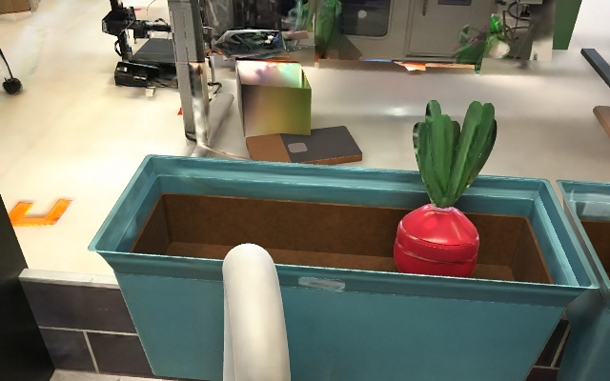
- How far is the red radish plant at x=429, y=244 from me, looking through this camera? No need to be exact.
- Approx. 32 cm.
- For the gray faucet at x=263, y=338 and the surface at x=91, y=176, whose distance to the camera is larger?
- The surface at x=91, y=176.
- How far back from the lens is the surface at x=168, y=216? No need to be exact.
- Approx. 38 cm.
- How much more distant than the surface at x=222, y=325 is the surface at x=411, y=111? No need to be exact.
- Approx. 168 cm.
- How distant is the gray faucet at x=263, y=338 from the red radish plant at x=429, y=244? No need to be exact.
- Approx. 15 cm.
